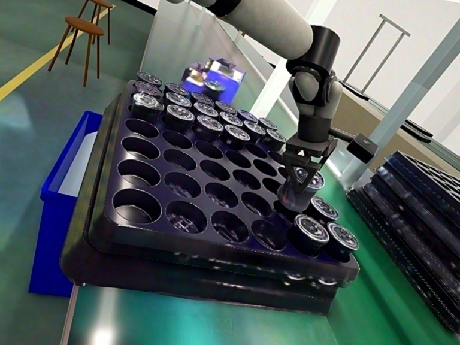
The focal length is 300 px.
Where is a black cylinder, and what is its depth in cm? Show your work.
Pixel: (310, 235)
Edges: (294, 222), (319, 247)
Apparent size = sqrt((319 - 294)^2 + (247 - 222)^2) = 35 px
Physical size: about 6.5 cm
Distance from the camera = focal length * physical size / apparent size = 300 * 6.5 / 35 = 55.7 cm
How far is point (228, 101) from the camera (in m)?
1.323
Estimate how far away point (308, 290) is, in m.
0.572
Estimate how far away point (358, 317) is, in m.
0.644
